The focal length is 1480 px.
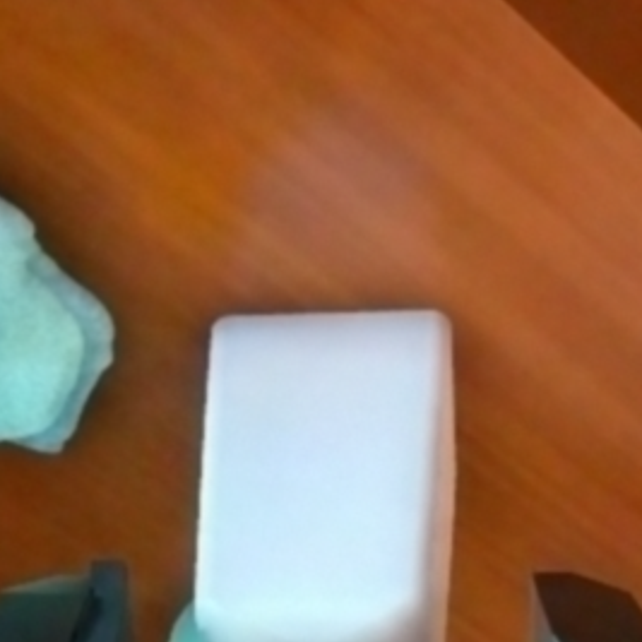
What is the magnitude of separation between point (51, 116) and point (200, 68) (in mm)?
22

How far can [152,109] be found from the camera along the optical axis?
0.659ft

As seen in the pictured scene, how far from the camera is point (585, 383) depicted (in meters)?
0.227

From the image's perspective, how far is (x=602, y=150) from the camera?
201mm

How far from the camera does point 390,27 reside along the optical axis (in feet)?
0.628

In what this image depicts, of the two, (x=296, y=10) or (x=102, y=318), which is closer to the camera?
(x=296, y=10)

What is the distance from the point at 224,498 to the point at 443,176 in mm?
53

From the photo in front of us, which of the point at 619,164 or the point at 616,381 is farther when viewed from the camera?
the point at 616,381

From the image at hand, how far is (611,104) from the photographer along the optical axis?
0.196m

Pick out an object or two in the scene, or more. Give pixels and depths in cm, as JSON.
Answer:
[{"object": "white container", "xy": [313, 393], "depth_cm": 20.8}]

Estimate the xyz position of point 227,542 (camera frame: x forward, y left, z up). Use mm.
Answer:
(189, 12, -28)

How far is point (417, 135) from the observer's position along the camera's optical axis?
20.1 cm

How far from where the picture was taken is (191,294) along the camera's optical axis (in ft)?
0.723

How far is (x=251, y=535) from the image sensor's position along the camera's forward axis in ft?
0.622

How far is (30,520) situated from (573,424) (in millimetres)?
92

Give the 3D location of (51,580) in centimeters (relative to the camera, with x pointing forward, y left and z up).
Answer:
(18.4, 3.3, -3.2)

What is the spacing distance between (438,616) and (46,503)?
0.268 ft

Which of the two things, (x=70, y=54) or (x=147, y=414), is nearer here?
(x=70, y=54)
